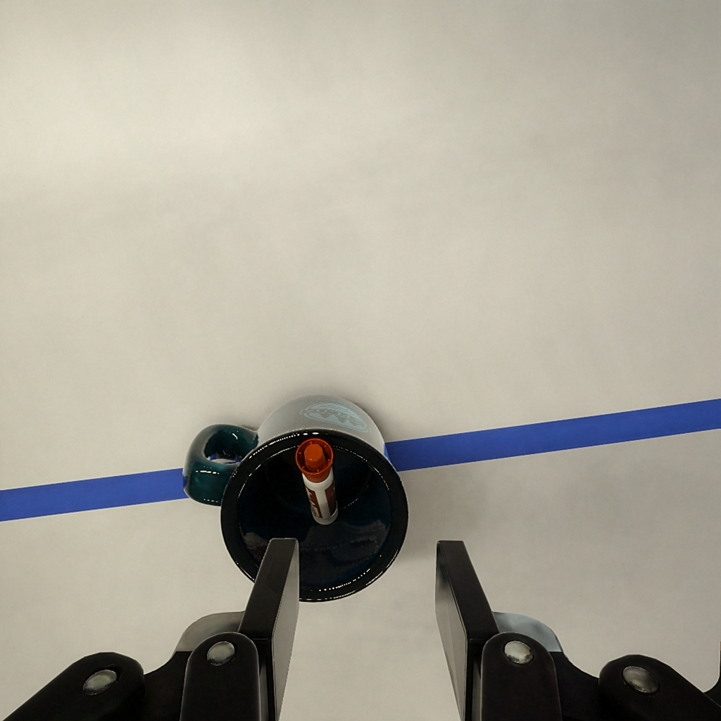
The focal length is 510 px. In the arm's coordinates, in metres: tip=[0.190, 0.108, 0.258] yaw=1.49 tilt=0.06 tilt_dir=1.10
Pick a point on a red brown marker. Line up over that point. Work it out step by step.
Red brown marker: at (324, 511)
Going straight down, the gripper lands at: (343, 375)
Error right in the picture ~ -0.015 m
Error up in the picture ~ -0.076 m
Picture right, in the arm's axes = (cos(yaw), sin(yaw)) = (cos(1.49), sin(1.49)) = (0.081, 0.997)
Picture up, in the arm's axes = (-sin(yaw), cos(yaw)) = (-0.997, 0.081)
Move = error right * picture right + error up * picture up = -0.015 * (0.081, 0.997) + (-0.076) * (-0.997, 0.081) = (0.075, -0.021) m
Goal = tip + move = (0.190, 0.108) + (0.075, -0.021) = (0.265, 0.087) m
Length of the move = sqrt(0.075**2 + (-0.021)**2) = 0.078 m
Lined up before the move (within 0.02 m)? 0.078 >= 0.02, so no
